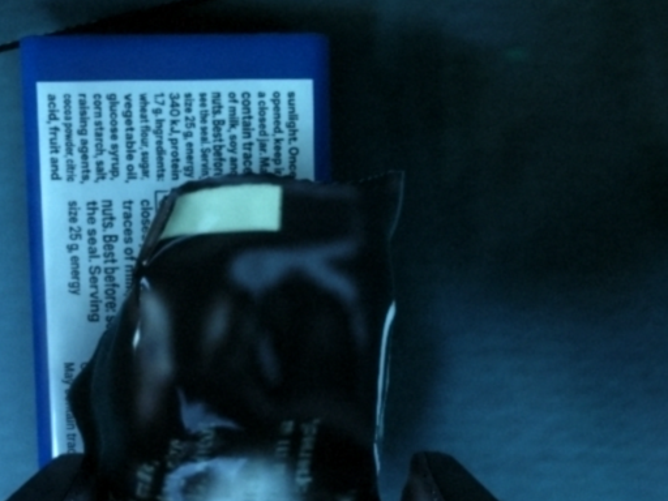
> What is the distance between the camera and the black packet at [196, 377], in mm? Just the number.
76
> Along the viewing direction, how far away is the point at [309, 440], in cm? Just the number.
7.9
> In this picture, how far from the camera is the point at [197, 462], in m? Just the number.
0.078
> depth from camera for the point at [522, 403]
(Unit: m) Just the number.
0.147
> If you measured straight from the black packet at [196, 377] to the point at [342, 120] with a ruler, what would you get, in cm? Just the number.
7.3
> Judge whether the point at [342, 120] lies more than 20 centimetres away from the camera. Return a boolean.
False
